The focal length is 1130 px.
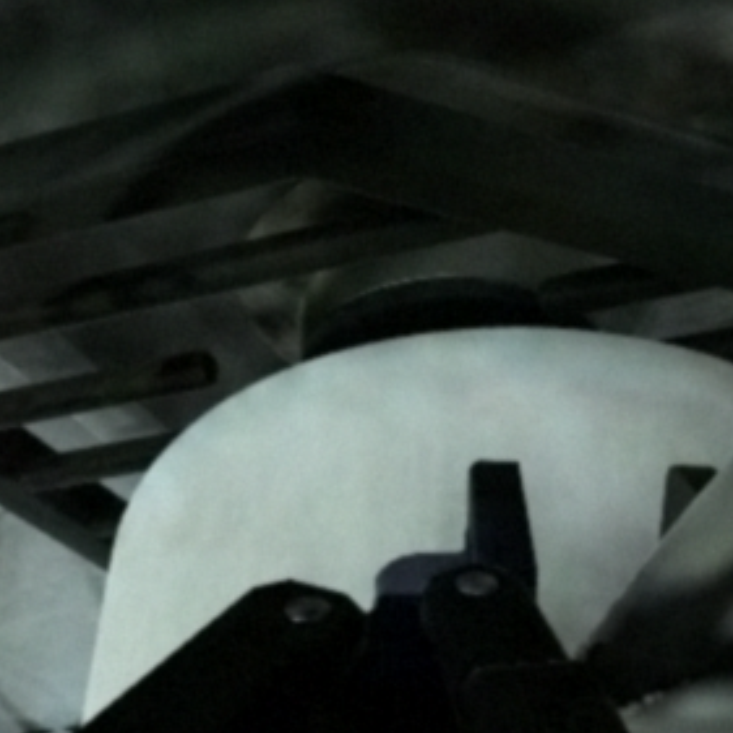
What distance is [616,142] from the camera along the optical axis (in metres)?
0.29

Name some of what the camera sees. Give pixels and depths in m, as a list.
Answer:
- hob grate (24, 189): 0.222 m

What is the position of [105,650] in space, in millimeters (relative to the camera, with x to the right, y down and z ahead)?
(-54, 59, 241)

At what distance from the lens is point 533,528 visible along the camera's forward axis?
0.20 m

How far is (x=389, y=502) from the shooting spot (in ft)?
0.67

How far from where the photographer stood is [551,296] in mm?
249

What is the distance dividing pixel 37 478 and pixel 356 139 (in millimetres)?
169

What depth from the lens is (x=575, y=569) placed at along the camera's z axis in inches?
7.51

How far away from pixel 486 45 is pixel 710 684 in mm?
184

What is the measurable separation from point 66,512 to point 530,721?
27.5 centimetres

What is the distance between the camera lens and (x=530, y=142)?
22.3cm

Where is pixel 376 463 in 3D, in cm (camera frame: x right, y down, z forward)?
(0.2, 1.8, 20.9)

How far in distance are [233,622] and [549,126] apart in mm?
201

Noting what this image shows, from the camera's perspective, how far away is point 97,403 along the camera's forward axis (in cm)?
28.9

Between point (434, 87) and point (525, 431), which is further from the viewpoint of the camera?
point (434, 87)

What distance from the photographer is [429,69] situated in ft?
0.89

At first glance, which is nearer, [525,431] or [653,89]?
[525,431]

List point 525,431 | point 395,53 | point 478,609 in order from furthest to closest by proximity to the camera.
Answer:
point 395,53
point 525,431
point 478,609
